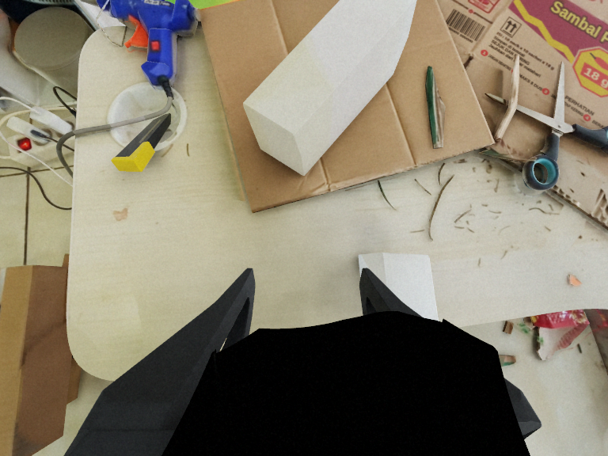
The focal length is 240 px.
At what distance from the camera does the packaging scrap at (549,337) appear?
45.2 centimetres
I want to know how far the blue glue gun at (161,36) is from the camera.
24.9 centimetres
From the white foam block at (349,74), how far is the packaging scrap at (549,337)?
59.9 centimetres
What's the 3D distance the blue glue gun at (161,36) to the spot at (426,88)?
28.2 centimetres
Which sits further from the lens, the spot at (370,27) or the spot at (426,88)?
the spot at (426,88)
